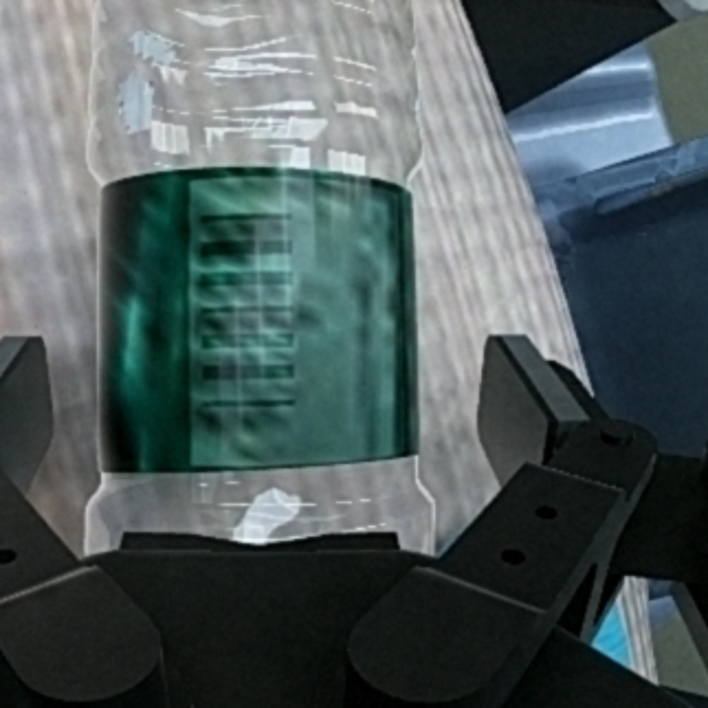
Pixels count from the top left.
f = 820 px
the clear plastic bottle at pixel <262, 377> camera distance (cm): 12.3
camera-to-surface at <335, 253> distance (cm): 12.7
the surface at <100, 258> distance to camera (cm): 13.8
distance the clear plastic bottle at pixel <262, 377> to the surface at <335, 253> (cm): 2.3
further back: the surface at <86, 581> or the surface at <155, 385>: surface at <155, 385>
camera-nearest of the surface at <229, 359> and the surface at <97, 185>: surface at <229, 359>
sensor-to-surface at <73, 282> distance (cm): 17.2
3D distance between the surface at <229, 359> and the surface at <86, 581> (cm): 6.0
